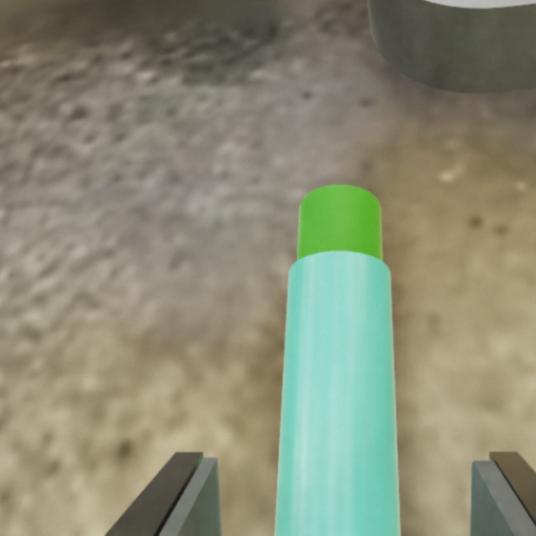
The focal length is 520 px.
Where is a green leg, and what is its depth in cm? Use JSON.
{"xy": [355, 426], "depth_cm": 9.5}
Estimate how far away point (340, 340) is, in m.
0.102
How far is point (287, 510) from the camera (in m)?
0.093
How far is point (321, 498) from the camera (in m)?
0.090
